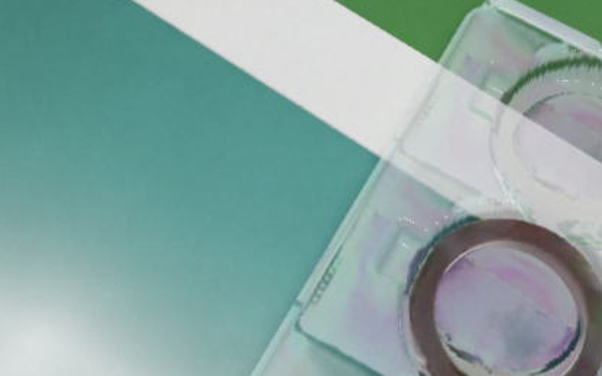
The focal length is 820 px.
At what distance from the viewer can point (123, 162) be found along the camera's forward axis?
0.255 metres

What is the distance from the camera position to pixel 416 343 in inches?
8.60

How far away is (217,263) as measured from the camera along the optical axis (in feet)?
0.794

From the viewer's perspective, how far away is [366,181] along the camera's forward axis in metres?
0.253

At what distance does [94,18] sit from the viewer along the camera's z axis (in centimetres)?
27.5

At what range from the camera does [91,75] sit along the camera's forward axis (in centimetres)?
26.7

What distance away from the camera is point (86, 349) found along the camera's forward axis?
0.762ft

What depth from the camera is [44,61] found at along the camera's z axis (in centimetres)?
26.8
